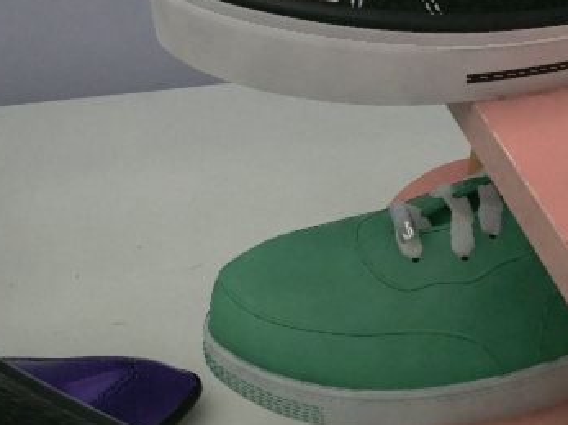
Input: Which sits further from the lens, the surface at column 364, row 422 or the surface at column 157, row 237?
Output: In this photo, of the surface at column 157, row 237 and the surface at column 364, row 422, the more distant one is the surface at column 157, row 237.
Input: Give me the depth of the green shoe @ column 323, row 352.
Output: The camera is separated from the green shoe @ column 323, row 352 by 14 inches.
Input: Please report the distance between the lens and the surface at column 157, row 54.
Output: Seen from the camera, the surface at column 157, row 54 lies at a depth of 36 inches.
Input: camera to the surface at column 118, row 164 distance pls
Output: The distance from the camera to the surface at column 118, row 164 is 32 inches.
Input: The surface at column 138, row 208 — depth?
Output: In this image, the depth of the surface at column 138, row 208 is roughly 30 inches.
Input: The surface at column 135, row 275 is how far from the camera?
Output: The depth of the surface at column 135, row 275 is 28 inches.
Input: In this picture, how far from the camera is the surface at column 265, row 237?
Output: The picture puts the surface at column 265, row 237 at a depth of 29 inches.
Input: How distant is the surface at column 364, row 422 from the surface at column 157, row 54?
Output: The surface at column 364, row 422 lies at a distance from the surface at column 157, row 54 of about 25 inches.
